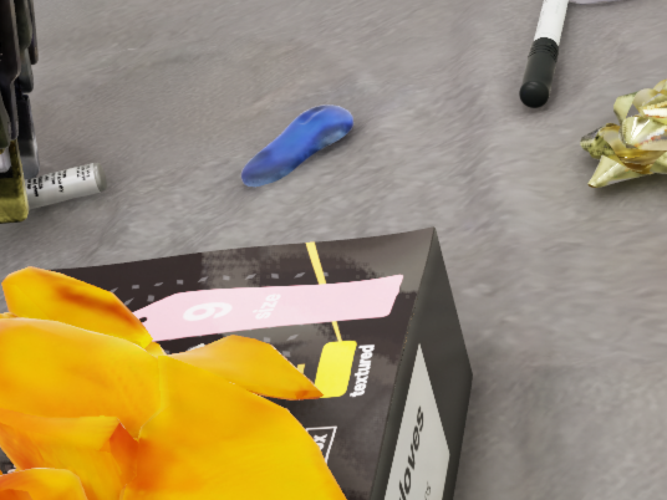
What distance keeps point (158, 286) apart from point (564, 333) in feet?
0.42

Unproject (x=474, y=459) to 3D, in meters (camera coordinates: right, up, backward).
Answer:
(0.041, -0.061, -0.412)

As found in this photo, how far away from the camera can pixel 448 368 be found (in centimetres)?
41.3

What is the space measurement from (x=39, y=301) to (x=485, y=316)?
17.3 centimetres

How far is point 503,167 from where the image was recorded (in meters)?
0.55

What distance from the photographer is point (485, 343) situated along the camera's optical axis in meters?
0.45

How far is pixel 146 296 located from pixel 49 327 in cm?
8.9

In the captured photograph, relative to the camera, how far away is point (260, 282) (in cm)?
41.5

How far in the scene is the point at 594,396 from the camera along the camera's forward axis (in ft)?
1.36

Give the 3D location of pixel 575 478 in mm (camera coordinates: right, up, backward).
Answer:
(67, -63, -391)

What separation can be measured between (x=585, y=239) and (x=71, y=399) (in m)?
0.23

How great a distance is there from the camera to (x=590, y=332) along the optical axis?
445mm

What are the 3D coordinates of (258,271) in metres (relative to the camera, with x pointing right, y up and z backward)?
(-0.023, -0.007, -0.421)

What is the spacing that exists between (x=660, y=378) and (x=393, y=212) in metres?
0.16

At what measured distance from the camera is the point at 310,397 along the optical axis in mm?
329

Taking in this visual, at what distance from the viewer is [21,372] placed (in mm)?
324

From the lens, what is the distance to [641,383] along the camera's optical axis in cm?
41.5
